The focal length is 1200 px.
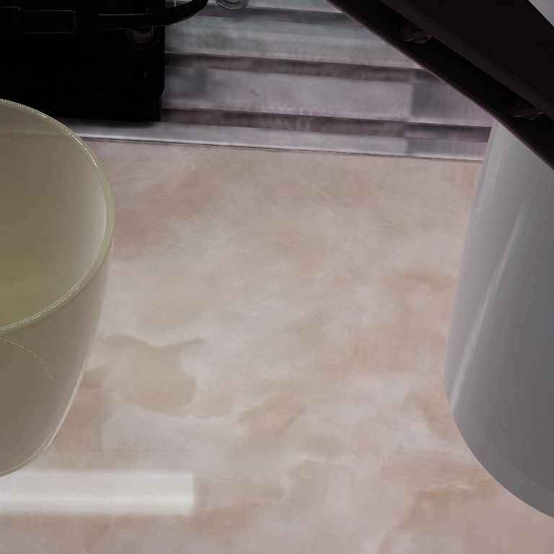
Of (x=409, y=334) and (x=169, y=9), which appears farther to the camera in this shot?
(x=169, y=9)

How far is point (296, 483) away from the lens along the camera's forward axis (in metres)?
0.37

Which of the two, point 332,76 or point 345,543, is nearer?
point 345,543

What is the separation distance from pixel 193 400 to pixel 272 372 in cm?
2.9

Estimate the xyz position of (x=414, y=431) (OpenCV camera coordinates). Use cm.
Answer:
(4.5, 5.0, 39.0)

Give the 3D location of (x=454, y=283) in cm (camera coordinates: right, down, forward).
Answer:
(6.4, 0.2, 42.7)

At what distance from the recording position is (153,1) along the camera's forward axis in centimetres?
47.5

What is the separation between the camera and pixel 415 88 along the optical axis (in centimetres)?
48.3

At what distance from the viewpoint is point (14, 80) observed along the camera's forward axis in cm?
44.0

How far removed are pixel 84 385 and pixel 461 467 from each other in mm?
124

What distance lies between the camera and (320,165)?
45.1 centimetres

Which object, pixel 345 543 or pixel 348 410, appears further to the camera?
pixel 348 410

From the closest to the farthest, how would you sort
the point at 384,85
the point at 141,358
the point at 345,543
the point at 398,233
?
the point at 345,543 < the point at 141,358 < the point at 398,233 < the point at 384,85

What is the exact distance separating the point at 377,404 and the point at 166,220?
0.10m

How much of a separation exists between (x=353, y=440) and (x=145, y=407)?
6.7cm

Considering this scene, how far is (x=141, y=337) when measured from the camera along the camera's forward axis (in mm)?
396

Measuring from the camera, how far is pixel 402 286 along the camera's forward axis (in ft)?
1.39

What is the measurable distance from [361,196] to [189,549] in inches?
6.05

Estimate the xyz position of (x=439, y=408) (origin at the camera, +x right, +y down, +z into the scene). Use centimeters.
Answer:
(5.4, 4.4, 39.6)

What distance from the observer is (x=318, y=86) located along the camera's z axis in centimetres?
47.5

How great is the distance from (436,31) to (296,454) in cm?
26.8

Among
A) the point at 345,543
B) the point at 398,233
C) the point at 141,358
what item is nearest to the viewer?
the point at 345,543

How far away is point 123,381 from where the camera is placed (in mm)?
385
